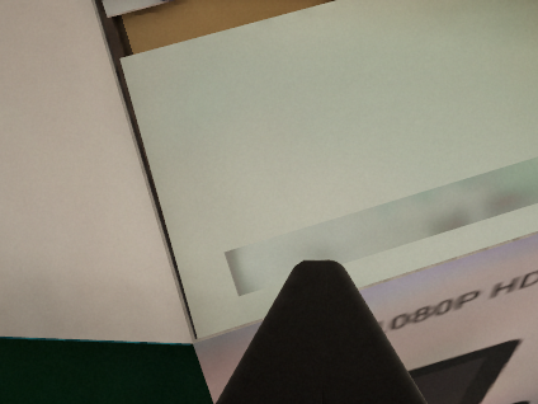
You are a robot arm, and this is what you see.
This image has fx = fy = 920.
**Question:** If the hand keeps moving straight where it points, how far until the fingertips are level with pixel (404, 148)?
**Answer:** about 82 mm

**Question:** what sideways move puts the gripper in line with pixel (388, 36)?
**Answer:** 15 mm right

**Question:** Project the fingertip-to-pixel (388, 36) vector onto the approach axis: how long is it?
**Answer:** about 108 mm

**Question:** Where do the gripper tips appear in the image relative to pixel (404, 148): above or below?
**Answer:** below

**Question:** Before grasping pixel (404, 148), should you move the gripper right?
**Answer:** yes

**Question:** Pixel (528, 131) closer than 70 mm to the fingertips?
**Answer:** no

